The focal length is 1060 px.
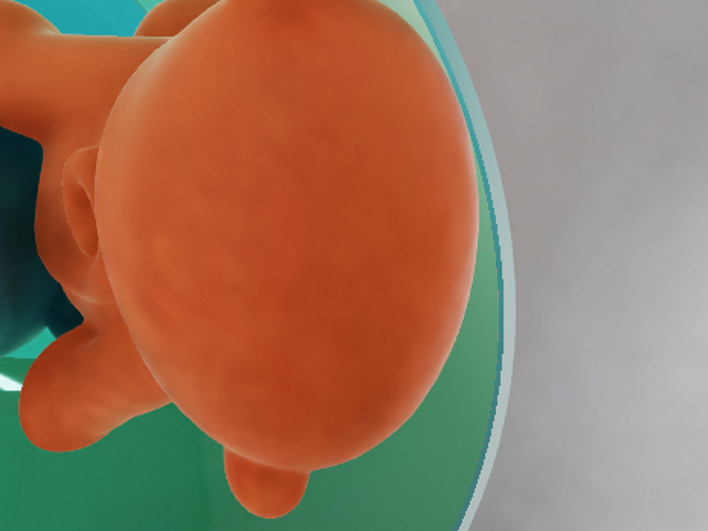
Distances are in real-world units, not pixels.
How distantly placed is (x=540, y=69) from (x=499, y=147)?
15 millimetres

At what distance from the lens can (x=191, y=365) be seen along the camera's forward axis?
0.10 meters

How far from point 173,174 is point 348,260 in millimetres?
17

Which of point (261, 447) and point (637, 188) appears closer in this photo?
point (261, 447)

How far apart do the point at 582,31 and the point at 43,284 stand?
0.10 meters

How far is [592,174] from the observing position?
193 millimetres

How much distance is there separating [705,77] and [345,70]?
0.12m

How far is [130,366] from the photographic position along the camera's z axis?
0.13 meters

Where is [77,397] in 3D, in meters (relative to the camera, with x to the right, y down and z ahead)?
(-0.038, 0.018, 0.145)

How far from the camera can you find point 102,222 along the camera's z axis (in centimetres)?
10.6

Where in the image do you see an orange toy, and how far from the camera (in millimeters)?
(254, 296), 91 millimeters

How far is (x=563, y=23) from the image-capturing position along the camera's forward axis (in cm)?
18.2

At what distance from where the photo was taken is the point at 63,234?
139 millimetres

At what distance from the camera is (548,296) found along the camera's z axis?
20.3 cm

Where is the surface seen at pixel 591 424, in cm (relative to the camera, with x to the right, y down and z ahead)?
(4.9, 3.3, 21.6)

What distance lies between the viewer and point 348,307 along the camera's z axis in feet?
0.30

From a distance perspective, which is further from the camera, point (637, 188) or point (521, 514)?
point (521, 514)

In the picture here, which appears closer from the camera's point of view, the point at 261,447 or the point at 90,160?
the point at 261,447
